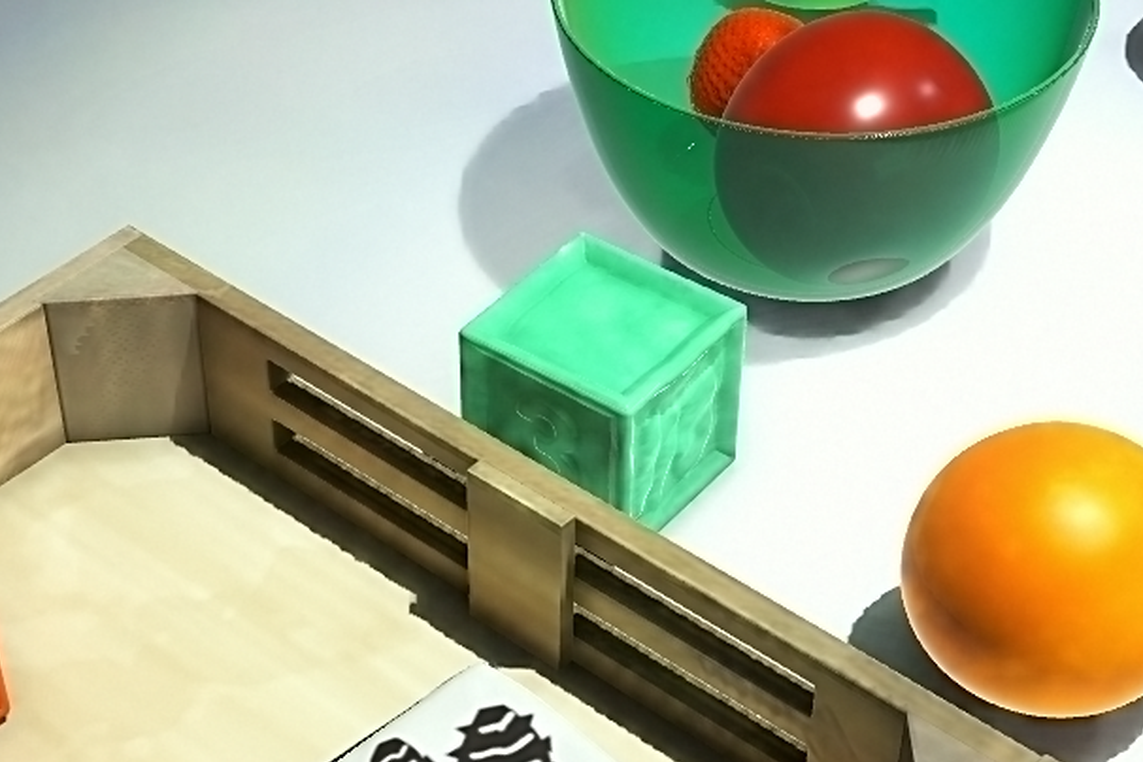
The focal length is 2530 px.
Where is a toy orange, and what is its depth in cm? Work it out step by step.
Position in the image: (1072, 536)
Edge pixels: (1055, 421), (1055, 716)
Span in the image = 716 - 421 = 295 px
Physical span ≈ 6.9 cm
Depth = focal length × physical span / span in the image = 2530 × 6.9 / 295 = 59.2 cm
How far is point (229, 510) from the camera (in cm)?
67.6
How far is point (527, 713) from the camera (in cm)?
51.0
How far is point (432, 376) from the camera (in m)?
0.72
